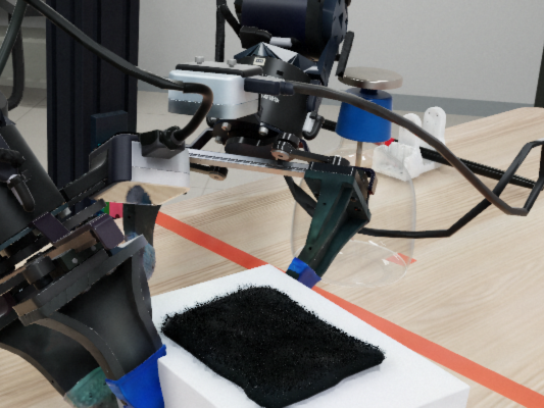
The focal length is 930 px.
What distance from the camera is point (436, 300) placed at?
2.263 ft

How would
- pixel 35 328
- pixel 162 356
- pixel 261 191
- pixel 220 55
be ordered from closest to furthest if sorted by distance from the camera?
pixel 162 356, pixel 35 328, pixel 220 55, pixel 261 191

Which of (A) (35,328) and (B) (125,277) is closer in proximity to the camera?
(B) (125,277)

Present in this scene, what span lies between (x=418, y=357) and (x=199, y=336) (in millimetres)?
108

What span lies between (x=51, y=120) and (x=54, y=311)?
48.7 cm

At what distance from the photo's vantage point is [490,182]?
3.116 feet

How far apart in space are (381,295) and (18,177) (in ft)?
1.141

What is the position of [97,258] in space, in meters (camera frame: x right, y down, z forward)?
(-0.077, 0.024, 0.412)

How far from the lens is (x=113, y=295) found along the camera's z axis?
42.7 cm

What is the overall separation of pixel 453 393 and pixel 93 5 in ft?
1.662

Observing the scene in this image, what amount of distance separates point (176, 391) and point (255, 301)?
75 millimetres

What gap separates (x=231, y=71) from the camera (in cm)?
51.0

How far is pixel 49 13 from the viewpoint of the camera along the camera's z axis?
0.402 metres

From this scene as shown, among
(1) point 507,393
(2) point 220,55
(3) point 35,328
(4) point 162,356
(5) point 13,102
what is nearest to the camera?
(4) point 162,356

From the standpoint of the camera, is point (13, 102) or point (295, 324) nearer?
point (295, 324)

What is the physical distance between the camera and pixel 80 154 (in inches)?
32.65

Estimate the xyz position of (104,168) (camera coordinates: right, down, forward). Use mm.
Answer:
(-85, -18, 474)

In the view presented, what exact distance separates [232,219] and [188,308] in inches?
13.38

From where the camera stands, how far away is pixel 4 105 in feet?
6.810

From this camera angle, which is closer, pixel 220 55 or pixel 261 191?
pixel 220 55

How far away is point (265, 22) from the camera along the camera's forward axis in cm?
60.6

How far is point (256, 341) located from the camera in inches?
17.54

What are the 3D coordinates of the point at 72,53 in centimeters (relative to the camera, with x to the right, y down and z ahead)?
(-17.3, -13.1, 81.1)
